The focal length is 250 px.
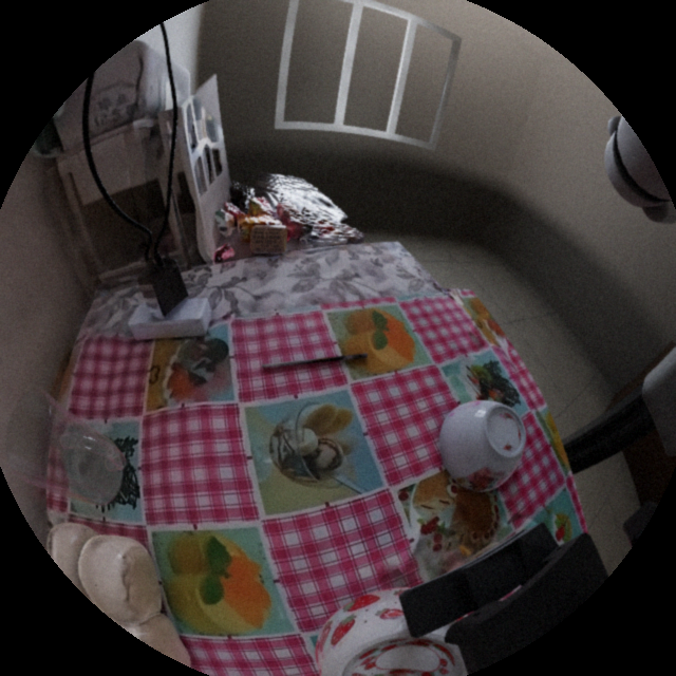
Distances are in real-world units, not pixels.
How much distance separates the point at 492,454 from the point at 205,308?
0.377 m

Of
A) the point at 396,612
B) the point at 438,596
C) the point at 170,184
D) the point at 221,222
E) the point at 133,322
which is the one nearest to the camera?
the point at 438,596

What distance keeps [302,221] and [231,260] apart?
6.88 inches

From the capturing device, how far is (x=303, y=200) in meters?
0.720

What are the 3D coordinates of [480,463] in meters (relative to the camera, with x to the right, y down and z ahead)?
(0.141, 0.124, 0.197)

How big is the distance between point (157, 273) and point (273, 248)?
22.3cm

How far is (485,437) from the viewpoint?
0.202 m

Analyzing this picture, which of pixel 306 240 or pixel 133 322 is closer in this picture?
pixel 133 322

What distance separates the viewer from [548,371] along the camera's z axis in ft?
4.444

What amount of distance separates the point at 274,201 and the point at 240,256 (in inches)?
12.75

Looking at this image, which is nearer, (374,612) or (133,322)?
(374,612)

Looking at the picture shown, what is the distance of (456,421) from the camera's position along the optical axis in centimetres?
23.9

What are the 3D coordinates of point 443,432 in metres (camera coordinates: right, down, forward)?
(0.117, 0.105, 0.247)

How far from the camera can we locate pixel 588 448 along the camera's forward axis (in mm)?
358

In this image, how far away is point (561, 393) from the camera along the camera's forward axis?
4.048ft

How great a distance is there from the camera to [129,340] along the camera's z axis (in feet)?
0.896

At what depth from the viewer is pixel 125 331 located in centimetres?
25.8
